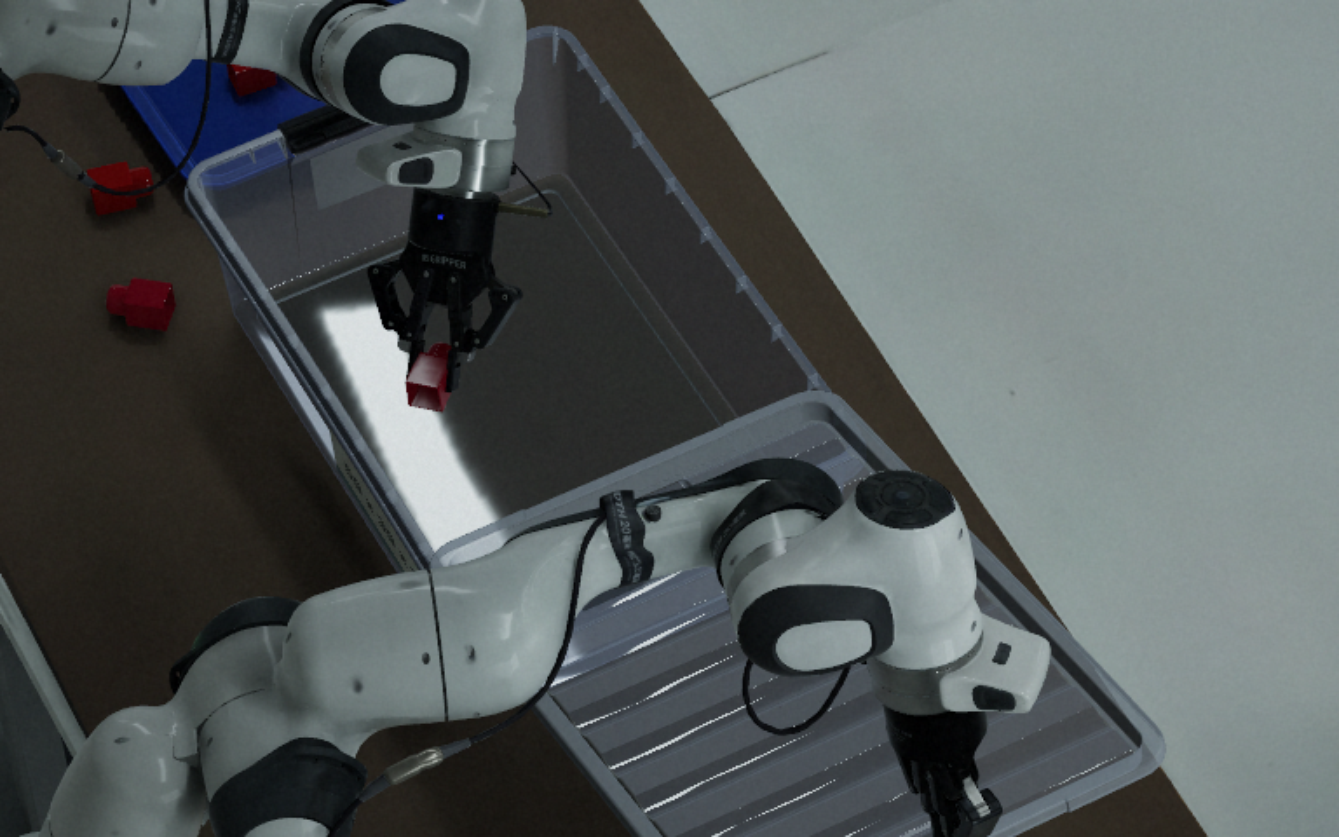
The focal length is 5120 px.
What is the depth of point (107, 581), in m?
4.455
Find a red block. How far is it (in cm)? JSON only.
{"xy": [429, 394], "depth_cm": 446.4}
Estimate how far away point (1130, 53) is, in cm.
482.1
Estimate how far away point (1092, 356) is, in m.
4.586
